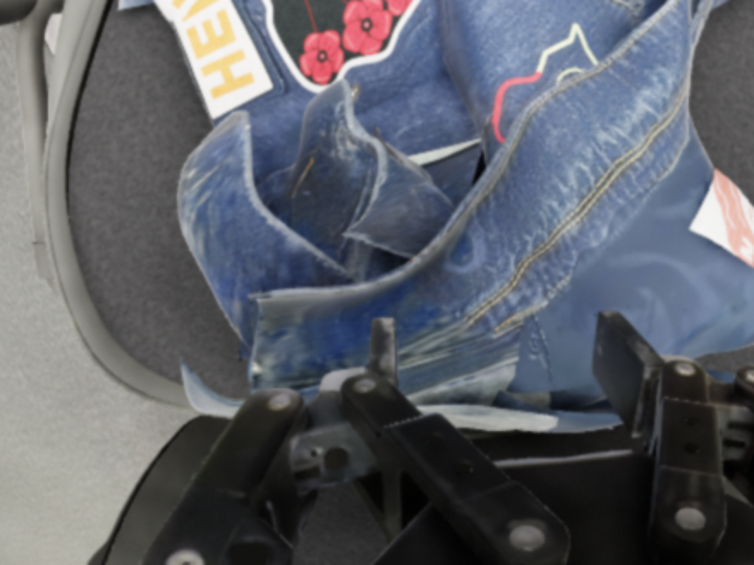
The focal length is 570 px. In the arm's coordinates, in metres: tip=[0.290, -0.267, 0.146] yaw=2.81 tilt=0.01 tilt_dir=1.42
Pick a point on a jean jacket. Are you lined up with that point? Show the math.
Jean jacket: pixel (383, 2)
Where the gripper would land: (468, 272)
Offset right in the image ~ -0.032 m
Offset up in the image ~ 0.121 m
Image right, in the arm's axes = (cos(yaw), sin(yaw)) = (cos(2.81), sin(2.81)) = (-0.946, 0.326)
Image up, in the arm's axes = (-sin(yaw), cos(yaw)) = (-0.326, -0.946)
Move = offset right * image right + offset up * image up = -0.032 * (-0.946, 0.326) + 0.121 * (-0.326, -0.946) = (-0.009, -0.125) m
Goal = tip + move = (0.290, -0.267) + (-0.009, -0.125) = (0.281, -0.392) m
Length of the move = sqrt((-0.009)**2 + (-0.125)**2) = 0.125 m
Lined up (within 0.02 m)? 0.125 >= 0.02, so no
